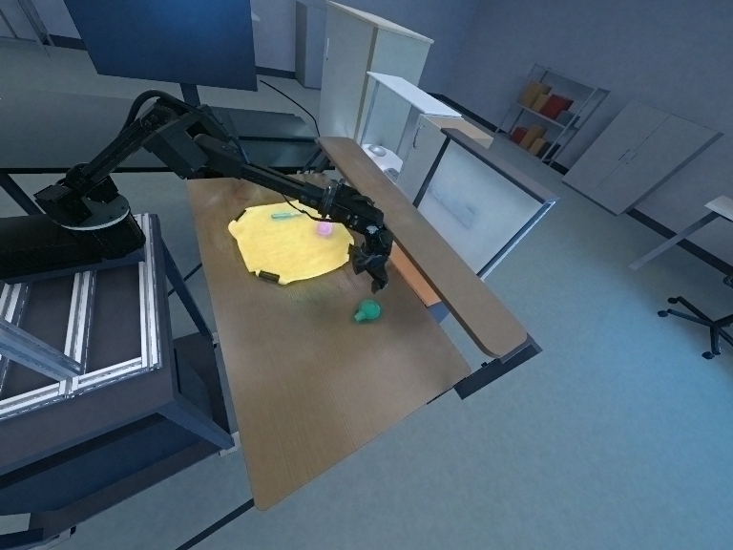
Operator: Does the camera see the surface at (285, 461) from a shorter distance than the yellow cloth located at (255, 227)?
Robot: yes
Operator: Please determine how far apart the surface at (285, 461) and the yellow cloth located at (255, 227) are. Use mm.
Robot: 522 millimetres
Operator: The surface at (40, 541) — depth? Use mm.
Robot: 595 millimetres
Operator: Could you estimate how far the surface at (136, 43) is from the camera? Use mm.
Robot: 894 millimetres
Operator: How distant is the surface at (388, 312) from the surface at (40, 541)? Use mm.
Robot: 1019 millimetres
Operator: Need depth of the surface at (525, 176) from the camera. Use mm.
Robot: 676 millimetres
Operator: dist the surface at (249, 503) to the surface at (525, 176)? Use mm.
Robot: 1070 millimetres
